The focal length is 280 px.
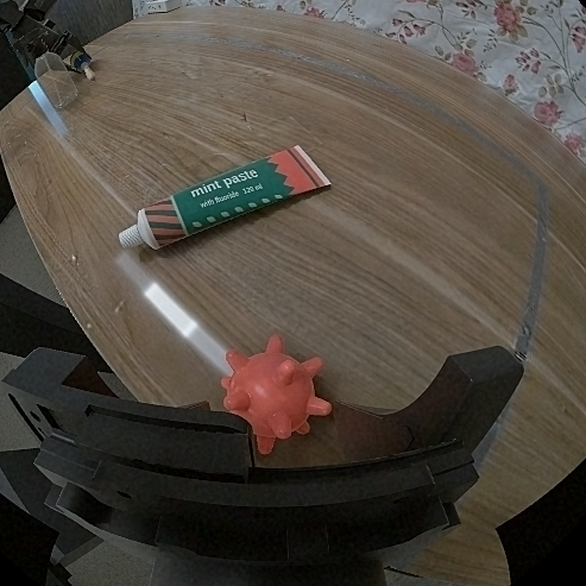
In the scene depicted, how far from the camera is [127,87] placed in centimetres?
30.8

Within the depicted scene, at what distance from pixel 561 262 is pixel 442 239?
0.20 meters

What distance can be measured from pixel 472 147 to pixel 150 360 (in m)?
0.43

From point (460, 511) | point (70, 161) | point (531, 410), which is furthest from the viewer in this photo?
point (70, 161)

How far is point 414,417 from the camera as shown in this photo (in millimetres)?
69

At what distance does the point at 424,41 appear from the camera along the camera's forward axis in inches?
13.99

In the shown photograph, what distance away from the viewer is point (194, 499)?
0.03 metres

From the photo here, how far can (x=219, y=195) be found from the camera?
20.3 cm

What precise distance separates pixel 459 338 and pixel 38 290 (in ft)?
5.80

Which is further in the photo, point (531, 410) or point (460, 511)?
point (531, 410)

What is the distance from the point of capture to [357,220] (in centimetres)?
22.9

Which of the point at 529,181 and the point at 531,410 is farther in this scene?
the point at 529,181

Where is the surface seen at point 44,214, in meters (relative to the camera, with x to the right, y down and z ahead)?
(-0.299, -0.085, 0.226)

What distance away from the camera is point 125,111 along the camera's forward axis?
0.930 feet

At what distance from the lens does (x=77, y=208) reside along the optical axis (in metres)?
0.23

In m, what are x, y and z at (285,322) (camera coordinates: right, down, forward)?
(-0.005, 0.022, 0.201)

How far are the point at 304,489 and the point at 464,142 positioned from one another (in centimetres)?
40.0
